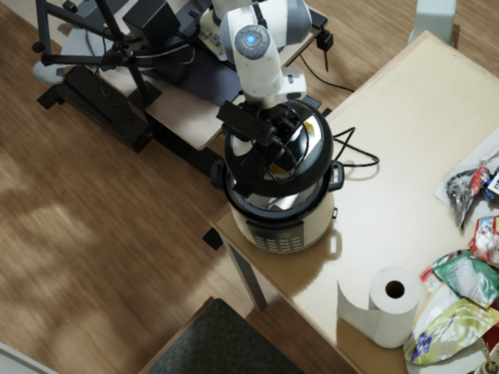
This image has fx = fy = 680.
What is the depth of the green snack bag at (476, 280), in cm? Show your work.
Real span ≈ 14.9 cm
Edge pixels: (451, 259), (496, 297)
Apparent span = √((496 - 451)² + (297 - 259)²) = 59 px
Depth = focal length · real span / apparent span = 680 · 14.9 / 59 = 171.7 cm
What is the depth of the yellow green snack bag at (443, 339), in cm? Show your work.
Real span ≈ 21.9 cm
Edge pixels: (413, 363), (484, 307)
Apparent span = √((484 - 413)² + (363 - 307)²) = 90 px
Depth = focal length · real span / apparent span = 680 · 21.9 / 90 = 165.5 cm
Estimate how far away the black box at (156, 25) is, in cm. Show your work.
Real span ≈ 14.3 cm
Edge pixels: (134, 4), (169, 37)
Apparent span = √((169 - 134)² + (37 - 4)²) = 48 px
Depth = focal length · real span / apparent span = 680 · 14.3 / 48 = 202.6 cm
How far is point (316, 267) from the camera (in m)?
1.791
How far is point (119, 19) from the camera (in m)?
2.220
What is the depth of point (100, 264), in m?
2.696
